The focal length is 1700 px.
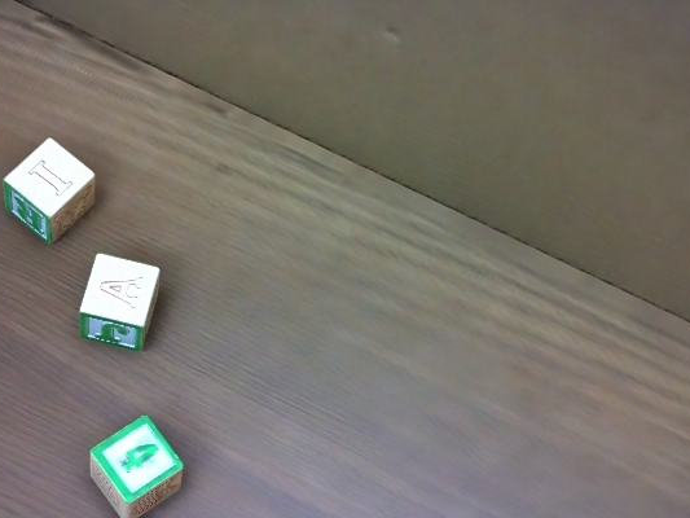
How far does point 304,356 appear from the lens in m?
0.790

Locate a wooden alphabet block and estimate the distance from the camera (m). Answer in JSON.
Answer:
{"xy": [104, 317], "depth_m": 0.753}

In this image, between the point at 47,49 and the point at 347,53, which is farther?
the point at 47,49

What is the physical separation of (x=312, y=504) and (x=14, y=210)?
0.196 meters

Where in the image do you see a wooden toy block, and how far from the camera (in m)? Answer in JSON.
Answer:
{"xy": [127, 455], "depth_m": 0.726}

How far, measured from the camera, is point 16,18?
84.9 centimetres

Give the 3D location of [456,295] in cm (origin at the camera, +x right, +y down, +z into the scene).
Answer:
(5.3, 1.8, 81.5)

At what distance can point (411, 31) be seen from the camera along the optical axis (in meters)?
0.733

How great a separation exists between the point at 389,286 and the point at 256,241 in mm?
67

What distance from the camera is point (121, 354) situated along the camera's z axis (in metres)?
0.779

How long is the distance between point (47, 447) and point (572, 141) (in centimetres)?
26.9

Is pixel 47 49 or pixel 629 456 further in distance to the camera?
pixel 47 49

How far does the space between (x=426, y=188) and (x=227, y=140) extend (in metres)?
0.101

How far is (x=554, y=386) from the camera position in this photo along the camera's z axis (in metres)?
0.801

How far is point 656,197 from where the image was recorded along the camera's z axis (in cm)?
75.6

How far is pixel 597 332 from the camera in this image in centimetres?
81.7

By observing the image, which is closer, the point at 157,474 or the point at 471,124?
the point at 157,474

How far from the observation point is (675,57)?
672 mm

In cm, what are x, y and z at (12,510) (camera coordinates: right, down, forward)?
(-14.4, 10.9, 74.0)
